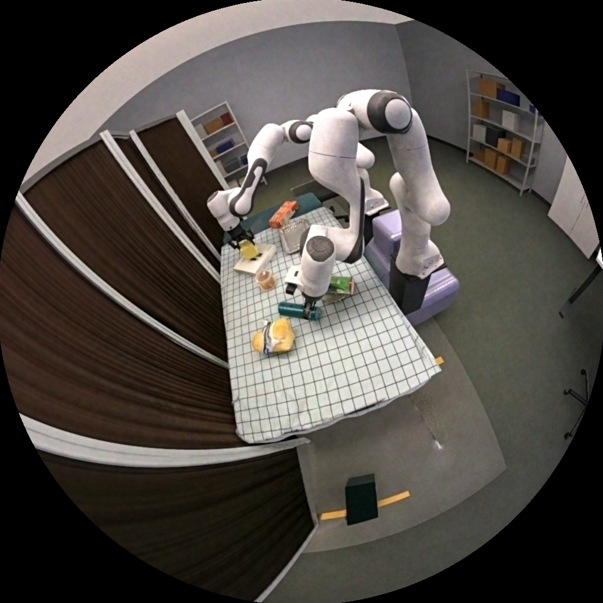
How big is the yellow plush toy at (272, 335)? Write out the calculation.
True span ≈ 14.9 cm
Opposite edges: (253, 336), (294, 334)
Apparent span = sqrt((294 - 253)^2 + (336 - 334)^2) = 41 px
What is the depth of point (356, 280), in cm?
85.1
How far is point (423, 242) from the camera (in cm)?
64.2
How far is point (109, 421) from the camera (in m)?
0.25
